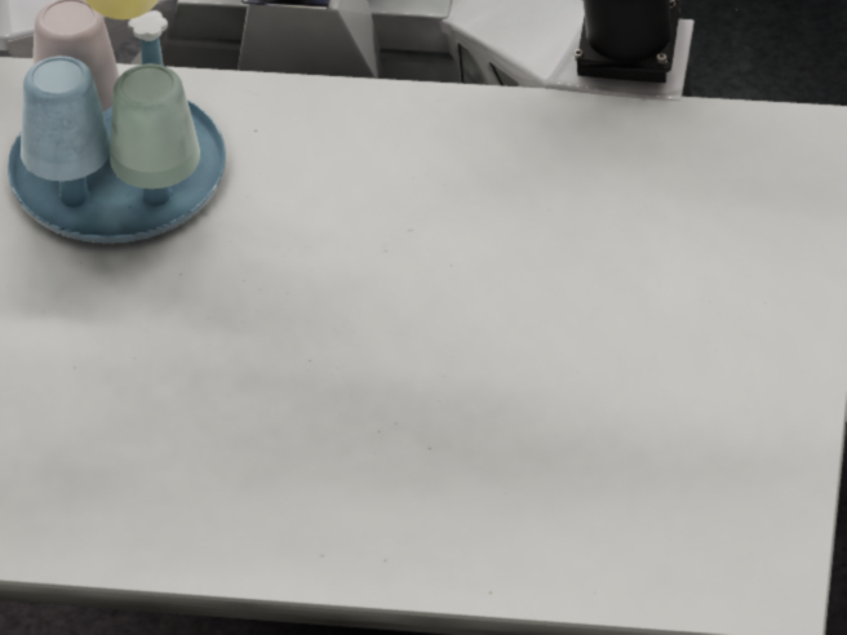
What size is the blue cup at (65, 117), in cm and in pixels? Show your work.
Actual span: about 10.1 cm
Opposite edges: (65, 56), (65, 180)
Span in pixels = 180 - 56 = 124 px
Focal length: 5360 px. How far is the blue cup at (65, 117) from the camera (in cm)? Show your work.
Distance from the camera = focal length * actual span / span in pixels = 5360 * 10.1 / 124 = 436.6 cm
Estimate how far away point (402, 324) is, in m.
4.32
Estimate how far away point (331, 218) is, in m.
4.41
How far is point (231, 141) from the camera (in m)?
4.49
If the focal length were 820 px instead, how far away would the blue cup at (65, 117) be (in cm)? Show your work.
Distance from the camera = focal length * actual span / span in pixels = 820 * 10.1 / 124 = 66.8 cm
